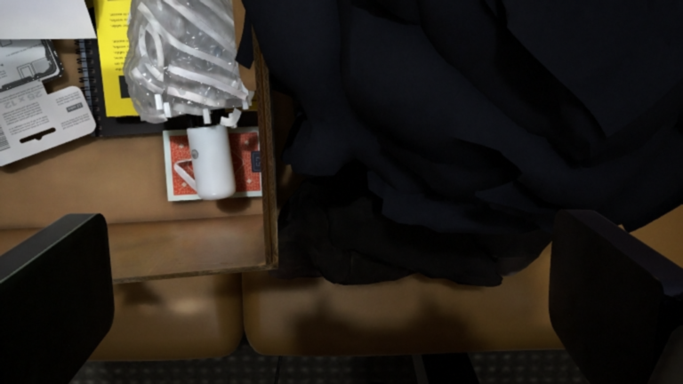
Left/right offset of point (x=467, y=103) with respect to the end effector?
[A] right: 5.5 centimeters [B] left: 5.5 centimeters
[A] right: 5.5 centimeters
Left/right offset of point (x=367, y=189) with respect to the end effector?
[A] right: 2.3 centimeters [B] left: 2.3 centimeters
[A] right: 2.3 centimeters
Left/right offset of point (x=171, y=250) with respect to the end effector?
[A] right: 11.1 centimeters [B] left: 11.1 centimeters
[B] left: 11.1 centimeters
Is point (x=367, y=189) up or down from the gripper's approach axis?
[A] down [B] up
[A] down
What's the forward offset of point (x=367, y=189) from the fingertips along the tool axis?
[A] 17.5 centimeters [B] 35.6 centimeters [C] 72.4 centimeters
[B] 35.6 centimeters
